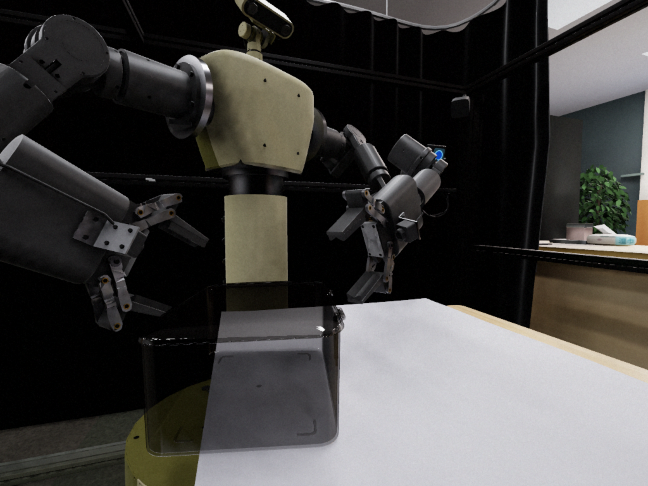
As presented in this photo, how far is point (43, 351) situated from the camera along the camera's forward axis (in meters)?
1.420

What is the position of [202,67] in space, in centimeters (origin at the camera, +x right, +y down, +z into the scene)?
(-23.5, -34.1, 64.5)

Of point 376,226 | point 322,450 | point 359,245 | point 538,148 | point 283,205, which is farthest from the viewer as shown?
point 359,245

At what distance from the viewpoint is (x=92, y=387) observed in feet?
4.877

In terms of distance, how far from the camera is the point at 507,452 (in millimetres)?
273

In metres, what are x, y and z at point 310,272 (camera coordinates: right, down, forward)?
(-0.073, 0.158, 1.783)

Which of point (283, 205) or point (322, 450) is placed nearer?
point (322, 450)

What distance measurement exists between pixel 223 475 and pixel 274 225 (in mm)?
591

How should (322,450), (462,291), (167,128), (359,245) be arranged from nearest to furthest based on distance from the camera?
1. (322,450)
2. (167,128)
3. (462,291)
4. (359,245)

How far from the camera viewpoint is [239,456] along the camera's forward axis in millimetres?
270

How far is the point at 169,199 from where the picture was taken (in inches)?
14.44

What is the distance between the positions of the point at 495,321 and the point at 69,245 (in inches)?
29.43

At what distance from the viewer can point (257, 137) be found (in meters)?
0.728

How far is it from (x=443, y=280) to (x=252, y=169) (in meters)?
1.684

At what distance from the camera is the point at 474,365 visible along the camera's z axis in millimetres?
443

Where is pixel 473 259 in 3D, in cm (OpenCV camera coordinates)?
(75.1, 8.5, 167.2)

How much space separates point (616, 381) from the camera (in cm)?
39.5

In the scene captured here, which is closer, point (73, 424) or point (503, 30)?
point (73, 424)

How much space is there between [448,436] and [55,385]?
69.80 inches

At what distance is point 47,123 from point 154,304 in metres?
1.516

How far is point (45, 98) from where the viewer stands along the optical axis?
451 mm

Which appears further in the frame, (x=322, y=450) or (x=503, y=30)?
(x=503, y=30)

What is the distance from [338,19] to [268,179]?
1403 mm
